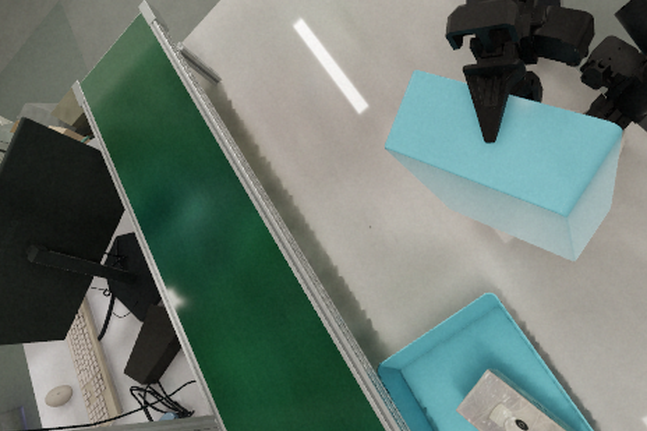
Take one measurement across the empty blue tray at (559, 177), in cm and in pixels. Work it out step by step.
Actual size ≈ 29.8 cm
Edge pixels: (396, 116), (611, 199)
Size in the image = sqrt((611 - 396)^2 + (199 - 116)^2) = 230 px
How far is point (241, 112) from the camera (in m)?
1.173
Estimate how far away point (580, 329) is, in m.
0.738
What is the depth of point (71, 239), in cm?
116.1
